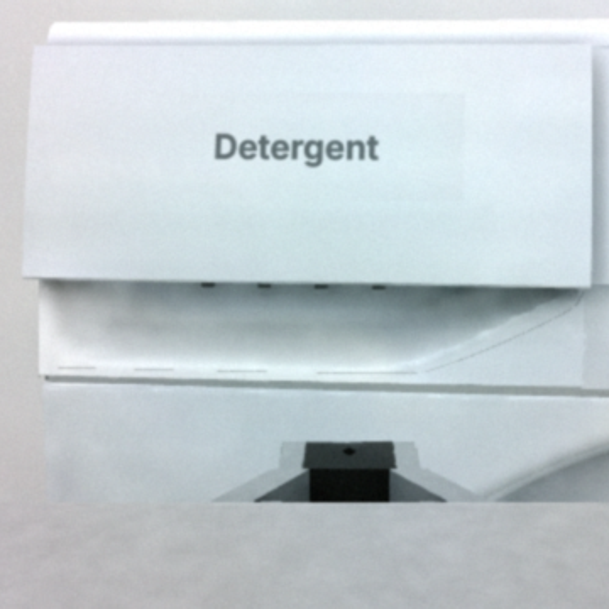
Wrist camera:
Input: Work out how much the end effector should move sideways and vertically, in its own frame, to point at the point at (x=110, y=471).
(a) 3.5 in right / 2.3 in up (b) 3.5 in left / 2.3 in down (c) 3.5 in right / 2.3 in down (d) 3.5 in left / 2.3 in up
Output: b
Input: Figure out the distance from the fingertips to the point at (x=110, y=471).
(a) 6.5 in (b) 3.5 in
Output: a
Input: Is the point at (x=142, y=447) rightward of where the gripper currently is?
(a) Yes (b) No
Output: b
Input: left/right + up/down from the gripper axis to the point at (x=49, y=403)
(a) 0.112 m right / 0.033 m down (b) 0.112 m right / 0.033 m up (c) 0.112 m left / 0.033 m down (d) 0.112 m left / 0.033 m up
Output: c
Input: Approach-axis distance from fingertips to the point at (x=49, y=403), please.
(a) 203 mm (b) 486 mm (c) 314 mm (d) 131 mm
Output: d
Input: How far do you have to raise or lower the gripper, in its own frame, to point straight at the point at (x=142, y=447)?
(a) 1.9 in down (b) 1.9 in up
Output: a
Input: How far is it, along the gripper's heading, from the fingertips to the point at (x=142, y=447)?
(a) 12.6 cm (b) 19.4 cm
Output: a
